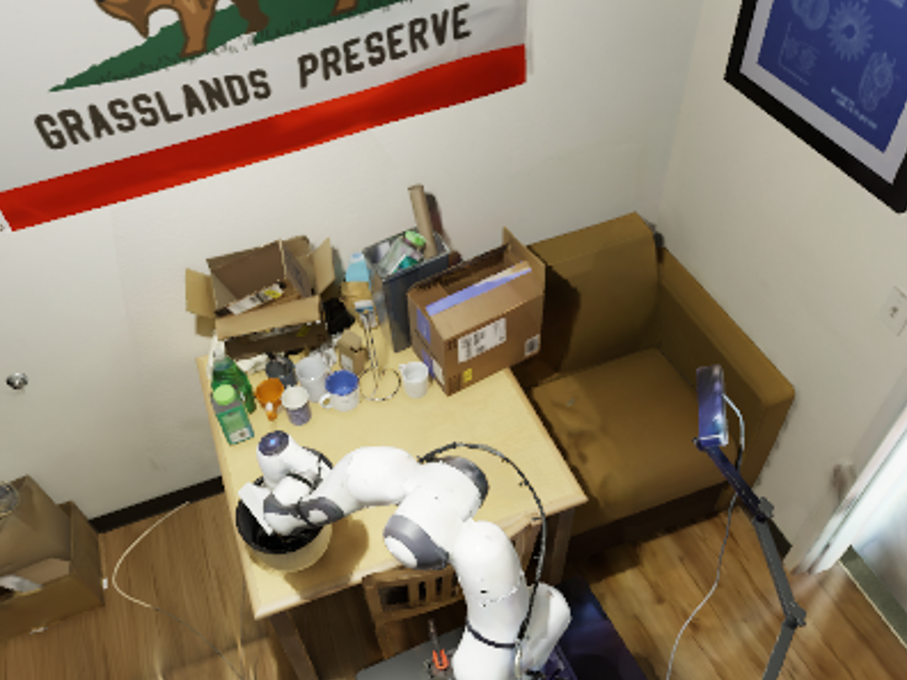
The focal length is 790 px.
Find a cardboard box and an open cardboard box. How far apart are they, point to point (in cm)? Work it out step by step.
Cardboard box: at (475, 301), depth: about 217.0 cm
Open cardboard box: at (253, 285), depth: about 235.8 cm
Difference across the image: about 63.7 cm
Depth difference = 235.8 - 217.0 = 18.8 cm
Distance = sqrt(difference across the image^2 + depth difference^2) = sqrt(63.7^2 + 18.8^2) = 66.4 cm
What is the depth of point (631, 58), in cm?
225.8
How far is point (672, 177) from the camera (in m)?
2.612
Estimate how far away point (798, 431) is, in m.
2.378
